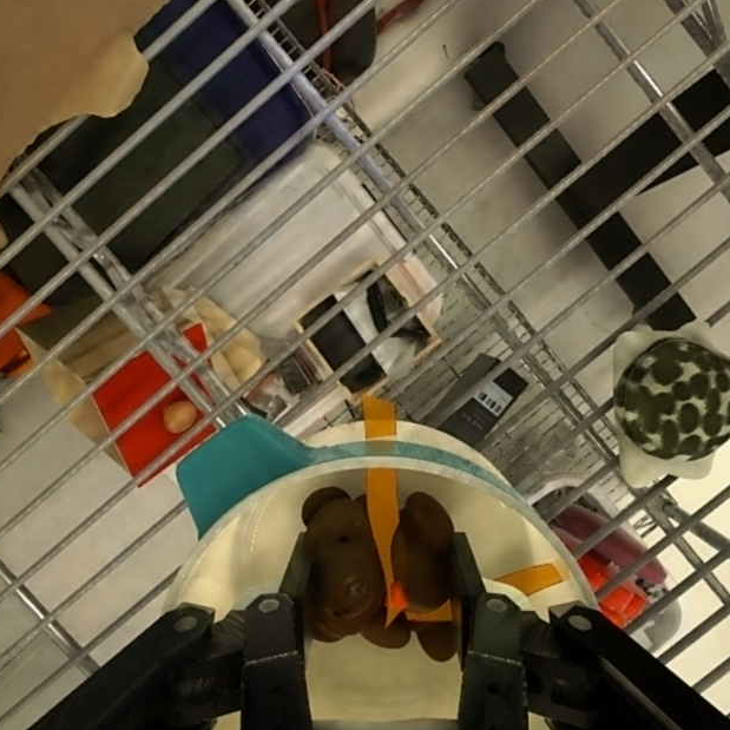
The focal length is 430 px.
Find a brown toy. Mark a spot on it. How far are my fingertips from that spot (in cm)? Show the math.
Where the fingertips would meet: at (382, 556), depth ≈ 15.6 cm
Brown toy: at (373, 572), depth ≈ 13.0 cm
Ahead = object depth - fingertip depth = 13.0 - 15.6 = -2.6 cm
Right of the fingertips ≈ -0.3 cm
Down from the fingertips ≈ -0.7 cm
Distance = sqrt(ahead^2 + right^2 + down^2) = sqrt((-2.6)^2 + (-0.3)^2 + (-0.7)^2) = 2.7 cm
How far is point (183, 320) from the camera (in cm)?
35.8
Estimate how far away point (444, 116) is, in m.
0.86
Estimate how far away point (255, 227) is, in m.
0.58
